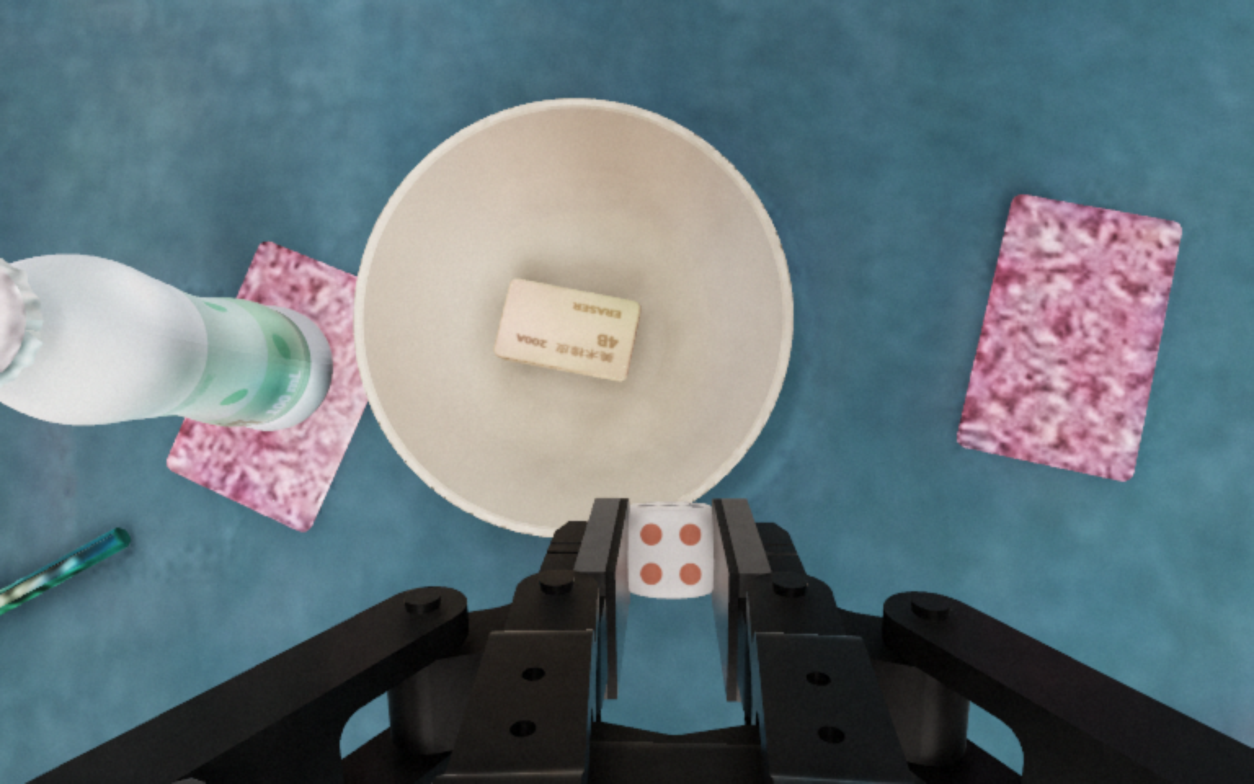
* **measured distance the white die located at [686, 556] to the cream eraser block located at [601, 332]:** 10.3 cm
* **closest to lens, the pink patterned card located at [1055, 262] or the white bottle located at [88, 309]:** the white bottle
* **grip width for the cream eraser block:** 2.6 cm
* **the pink patterned card located at [1055, 262] / the white bottle located at [88, 309] distance:** 26.7 cm
* **the pink patterned card located at [1055, 262] width:** 5.5 cm
